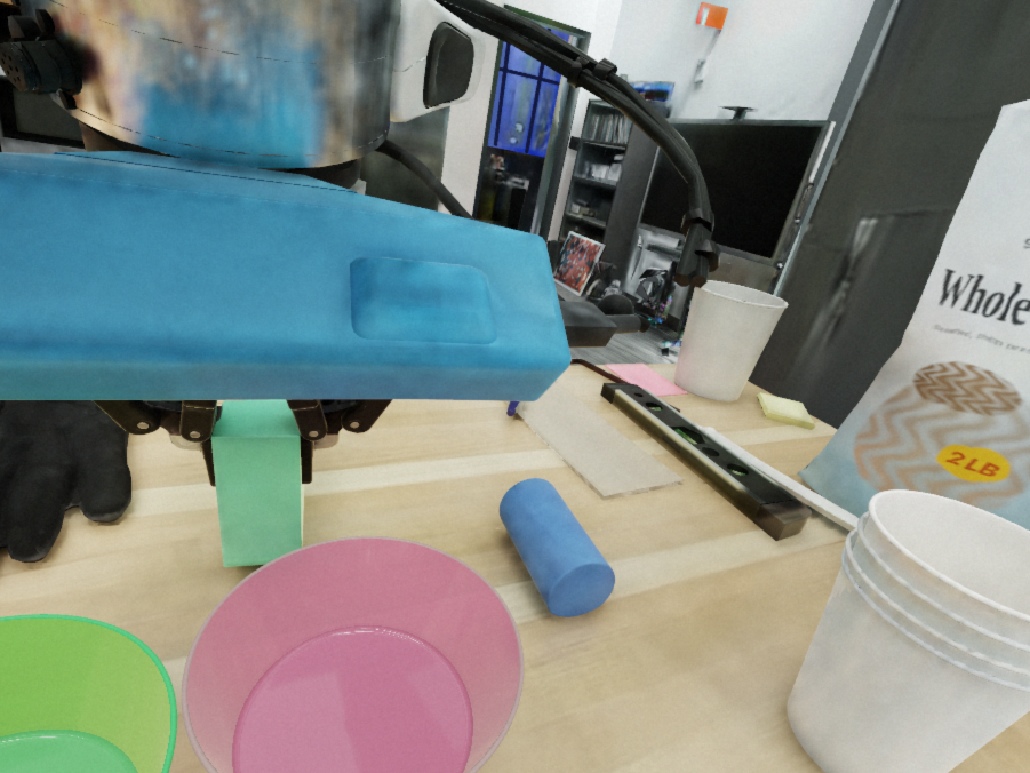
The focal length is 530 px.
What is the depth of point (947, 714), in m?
0.193
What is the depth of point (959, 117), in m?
0.696
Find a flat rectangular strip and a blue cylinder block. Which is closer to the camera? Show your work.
Flat rectangular strip: at (587, 446), depth: about 46.2 cm
Blue cylinder block: at (581, 588), depth: about 28.0 cm
Depths: 28.0 < 46.2
Closer to the camera: blue cylinder block
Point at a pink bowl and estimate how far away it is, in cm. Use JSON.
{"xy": [378, 651], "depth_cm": 24.9}
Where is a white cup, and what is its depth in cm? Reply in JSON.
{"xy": [727, 319], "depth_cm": 57.0}
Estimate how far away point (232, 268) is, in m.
0.101
